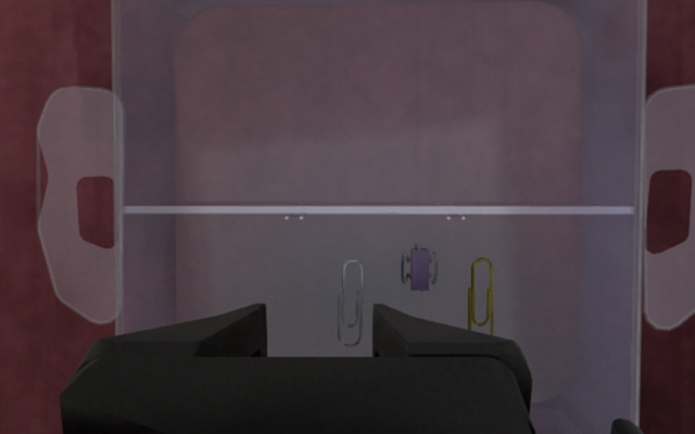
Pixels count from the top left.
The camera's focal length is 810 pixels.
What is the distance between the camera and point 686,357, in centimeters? 27.0 centimeters
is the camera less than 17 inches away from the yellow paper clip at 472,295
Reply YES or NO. YES
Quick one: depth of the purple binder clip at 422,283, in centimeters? 25.9 centimeters
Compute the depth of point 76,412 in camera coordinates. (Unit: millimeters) 120 millimeters
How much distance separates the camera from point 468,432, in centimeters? 11.0 centimeters
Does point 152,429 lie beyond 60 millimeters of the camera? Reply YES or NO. YES
